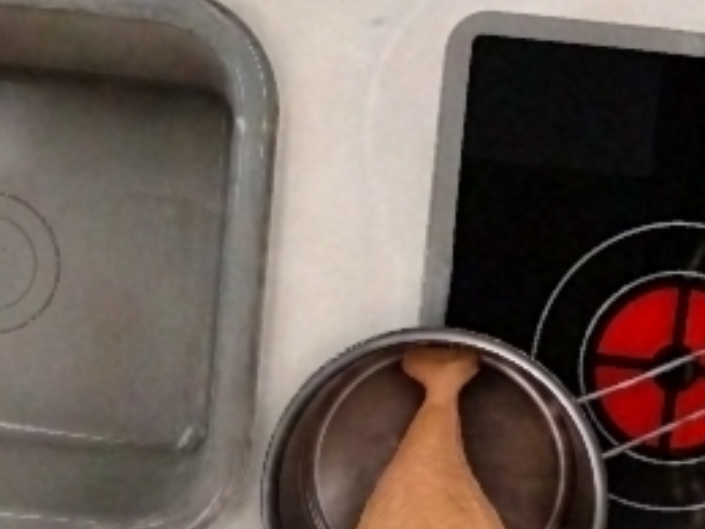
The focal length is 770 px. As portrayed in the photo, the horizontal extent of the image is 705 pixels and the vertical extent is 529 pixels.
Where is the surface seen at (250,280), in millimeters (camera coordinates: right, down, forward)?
(-31, 6, 250)

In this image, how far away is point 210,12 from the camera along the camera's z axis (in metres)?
0.250

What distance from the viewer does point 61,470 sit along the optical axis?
11.77 inches

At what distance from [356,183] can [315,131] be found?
0.067 ft

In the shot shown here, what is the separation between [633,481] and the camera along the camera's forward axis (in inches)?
9.17

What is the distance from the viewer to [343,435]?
0.803 ft

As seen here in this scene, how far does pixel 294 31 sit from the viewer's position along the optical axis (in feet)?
0.828

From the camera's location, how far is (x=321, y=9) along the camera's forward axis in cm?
25.1

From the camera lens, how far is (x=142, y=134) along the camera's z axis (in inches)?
12.86

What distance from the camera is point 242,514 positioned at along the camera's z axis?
0.256 meters

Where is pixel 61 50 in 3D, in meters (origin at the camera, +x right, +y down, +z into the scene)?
(-0.102, -0.075, 0.301)

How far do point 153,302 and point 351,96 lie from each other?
0.130m

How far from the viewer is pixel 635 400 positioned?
23.2 cm

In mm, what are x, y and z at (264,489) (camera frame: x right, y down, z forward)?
(-24, 64, 220)
